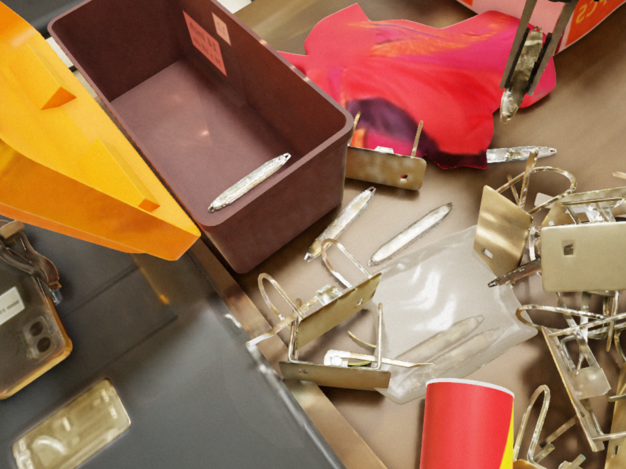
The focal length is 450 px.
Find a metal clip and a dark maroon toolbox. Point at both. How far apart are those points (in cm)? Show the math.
Metal clip: at (625, 263), depth ≈ 35.9 cm
Dark maroon toolbox: at (198, 98), depth ≈ 61.4 cm
Gap in the image plane ≈ 45.0 cm
Depth gap = 61.4 - 35.9 = 25.5 cm
Straight-line distance = √(gap in the image plane² + depth gap²) = √(45.0² + 25.5²) = 51.7 cm
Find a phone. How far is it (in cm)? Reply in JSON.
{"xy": [15, 326], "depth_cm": 44.2}
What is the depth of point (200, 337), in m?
0.43
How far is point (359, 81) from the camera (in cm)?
53.4
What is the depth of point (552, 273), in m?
0.37
